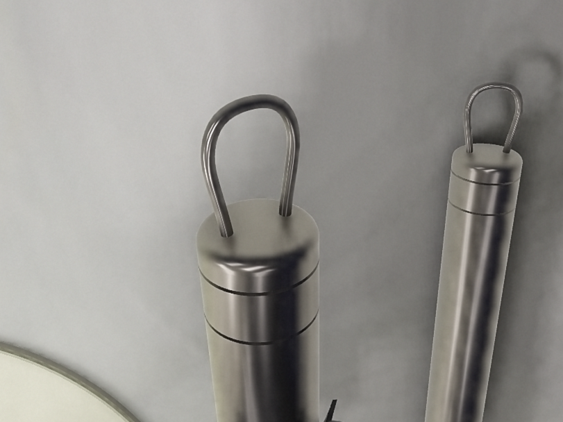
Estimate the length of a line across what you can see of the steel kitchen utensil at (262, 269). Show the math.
Real size ~ 1.4 cm
Edge pixels: (199, 269), (319, 269)
Size in the image = 319 - 199 = 120 px
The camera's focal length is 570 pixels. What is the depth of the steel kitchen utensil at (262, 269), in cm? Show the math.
Distance from the camera = focal length * real size / size in the image = 570 * 1.4 / 120 = 6.7 cm
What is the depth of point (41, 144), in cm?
14.9
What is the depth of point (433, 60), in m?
0.130
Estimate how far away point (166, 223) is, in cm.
15.5
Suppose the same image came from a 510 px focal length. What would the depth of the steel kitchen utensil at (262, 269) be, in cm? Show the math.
Distance from the camera = focal length * real size / size in the image = 510 * 1.4 / 120 = 6.0 cm
